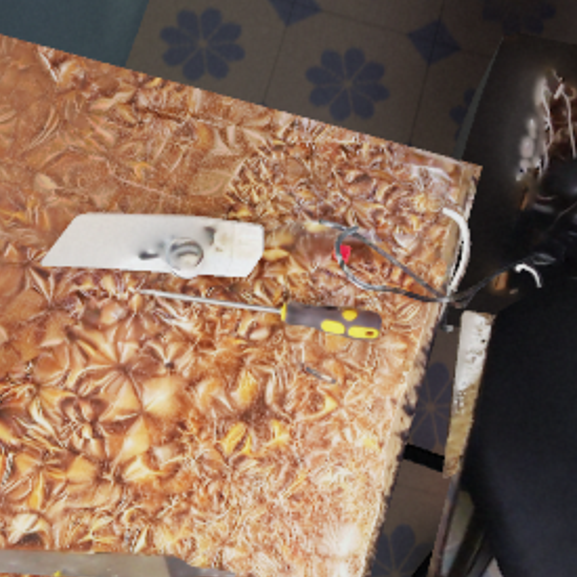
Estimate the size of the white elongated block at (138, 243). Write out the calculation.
Physical size: about 20.6 cm
Edges: (58, 238), (261, 252)
Apparent size = sqrt((261 - 58)^2 + (252 - 238)^2) = 203 px
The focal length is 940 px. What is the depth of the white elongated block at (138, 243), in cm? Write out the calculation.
Depth = focal length * physical size / apparent size = 940 * 20.6 / 203 = 95.4 cm
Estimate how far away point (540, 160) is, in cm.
163.6
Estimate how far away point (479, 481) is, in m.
1.297
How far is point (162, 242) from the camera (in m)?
0.970
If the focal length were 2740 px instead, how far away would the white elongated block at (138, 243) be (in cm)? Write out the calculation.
Depth = focal length * physical size / apparent size = 2740 * 20.6 / 203 = 278.0 cm
